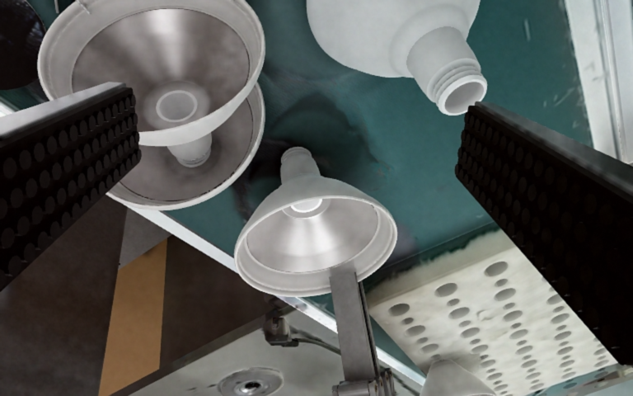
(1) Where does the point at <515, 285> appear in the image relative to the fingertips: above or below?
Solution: below
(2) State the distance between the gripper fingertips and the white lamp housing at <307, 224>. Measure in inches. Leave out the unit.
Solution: 10
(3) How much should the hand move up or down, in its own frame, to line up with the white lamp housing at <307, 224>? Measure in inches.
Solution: down: 5
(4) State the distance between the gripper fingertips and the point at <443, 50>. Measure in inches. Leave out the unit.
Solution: 5
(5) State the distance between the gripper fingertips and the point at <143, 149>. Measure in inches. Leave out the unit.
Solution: 8
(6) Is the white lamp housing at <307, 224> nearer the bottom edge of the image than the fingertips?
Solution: yes
